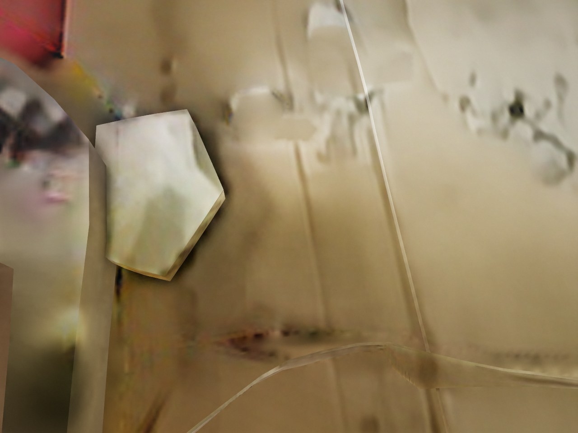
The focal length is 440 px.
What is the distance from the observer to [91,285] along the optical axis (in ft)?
0.385

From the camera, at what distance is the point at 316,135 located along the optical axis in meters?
0.163

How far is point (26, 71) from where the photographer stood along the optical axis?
15.7 cm

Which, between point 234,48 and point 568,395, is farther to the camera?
point 234,48

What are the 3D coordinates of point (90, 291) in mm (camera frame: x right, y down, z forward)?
(-52, 20, 116)

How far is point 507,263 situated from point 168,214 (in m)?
0.113

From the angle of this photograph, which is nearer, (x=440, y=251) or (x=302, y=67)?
(x=440, y=251)

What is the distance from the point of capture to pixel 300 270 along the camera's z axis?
0.475ft

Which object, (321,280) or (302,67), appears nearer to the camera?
(321,280)

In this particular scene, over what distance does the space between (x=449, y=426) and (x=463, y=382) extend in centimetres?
1.3

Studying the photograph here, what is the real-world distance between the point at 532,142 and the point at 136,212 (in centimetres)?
14.4

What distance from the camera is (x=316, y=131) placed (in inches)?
6.45

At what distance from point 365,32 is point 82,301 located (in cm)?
14.2

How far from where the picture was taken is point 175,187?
0.452 feet

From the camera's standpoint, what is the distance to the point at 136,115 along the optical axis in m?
0.153

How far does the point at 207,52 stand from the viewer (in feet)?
0.551

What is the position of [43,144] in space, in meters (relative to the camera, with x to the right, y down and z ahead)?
(-0.067, -0.020, 0.120)
